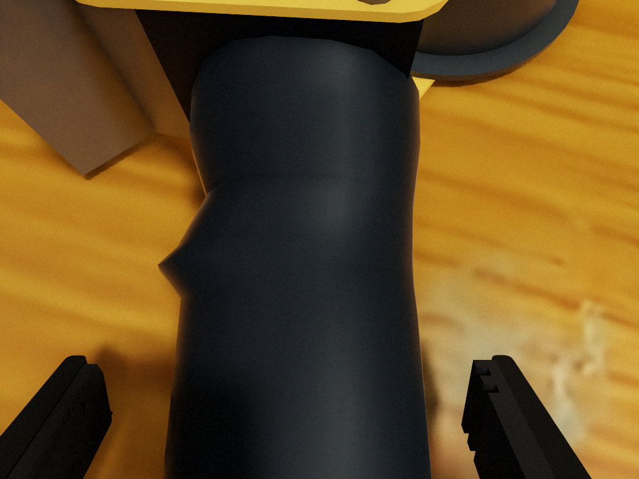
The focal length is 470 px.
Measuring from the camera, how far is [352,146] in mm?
72

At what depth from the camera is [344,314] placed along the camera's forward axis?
6.8 centimetres

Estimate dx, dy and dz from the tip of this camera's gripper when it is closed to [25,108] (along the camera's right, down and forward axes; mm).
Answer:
(-56, -56, 11)

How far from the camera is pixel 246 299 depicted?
6.9 cm

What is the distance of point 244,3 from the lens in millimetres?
63

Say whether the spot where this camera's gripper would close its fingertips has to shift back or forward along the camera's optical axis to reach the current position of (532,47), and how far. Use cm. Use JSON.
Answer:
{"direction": "forward", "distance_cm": 4.9}

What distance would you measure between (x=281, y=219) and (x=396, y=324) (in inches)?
0.94

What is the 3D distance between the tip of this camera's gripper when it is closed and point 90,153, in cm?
8.1

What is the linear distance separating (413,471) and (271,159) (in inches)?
1.98

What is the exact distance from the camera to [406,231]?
0.257 ft

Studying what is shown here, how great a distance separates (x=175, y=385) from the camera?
0.072 m

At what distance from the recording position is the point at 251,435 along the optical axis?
0.207 ft

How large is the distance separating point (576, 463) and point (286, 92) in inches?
2.61

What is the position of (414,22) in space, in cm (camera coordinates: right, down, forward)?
(1.3, -3.0, 6.5)

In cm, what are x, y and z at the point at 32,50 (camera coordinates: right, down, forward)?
(-5.5, -3.6, 8.9)

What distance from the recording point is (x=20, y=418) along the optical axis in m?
0.071

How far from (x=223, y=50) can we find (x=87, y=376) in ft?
0.194

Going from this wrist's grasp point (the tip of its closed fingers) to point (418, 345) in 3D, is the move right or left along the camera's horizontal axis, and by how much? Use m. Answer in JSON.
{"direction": "right", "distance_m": 0.021}

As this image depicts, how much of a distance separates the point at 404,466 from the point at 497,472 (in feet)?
0.058

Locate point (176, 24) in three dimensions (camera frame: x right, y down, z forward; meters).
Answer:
(-0.021, -0.031, 0.068)

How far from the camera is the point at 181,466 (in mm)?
65

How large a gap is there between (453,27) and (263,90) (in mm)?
80
